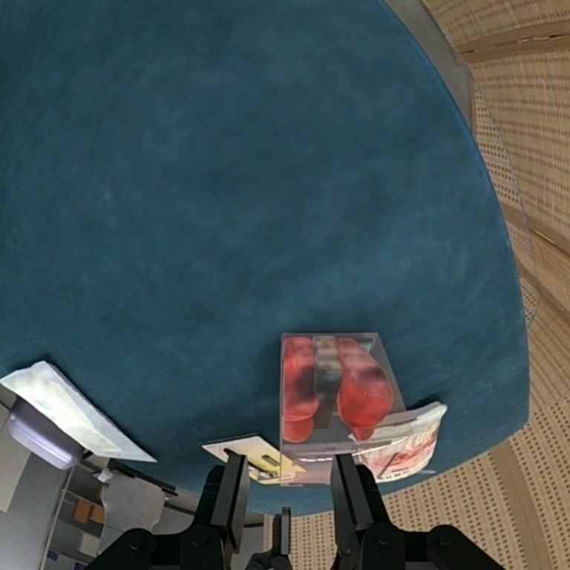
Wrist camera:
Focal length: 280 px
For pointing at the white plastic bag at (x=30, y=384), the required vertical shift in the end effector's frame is down.
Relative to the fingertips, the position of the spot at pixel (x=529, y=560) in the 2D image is lower.
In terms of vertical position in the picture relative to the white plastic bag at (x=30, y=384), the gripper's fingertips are further down.
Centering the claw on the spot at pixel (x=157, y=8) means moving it 8.0 centimetres to the left and 24.2 centimetres up.
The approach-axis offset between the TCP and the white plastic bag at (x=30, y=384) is 15.2 centimetres.
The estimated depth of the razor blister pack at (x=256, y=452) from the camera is 34.2 centimetres.
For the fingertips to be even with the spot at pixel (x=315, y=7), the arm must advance 5.3 centimetres.
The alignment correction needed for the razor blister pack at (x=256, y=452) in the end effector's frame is 4.2 centimetres to the left and 19.6 centimetres down.
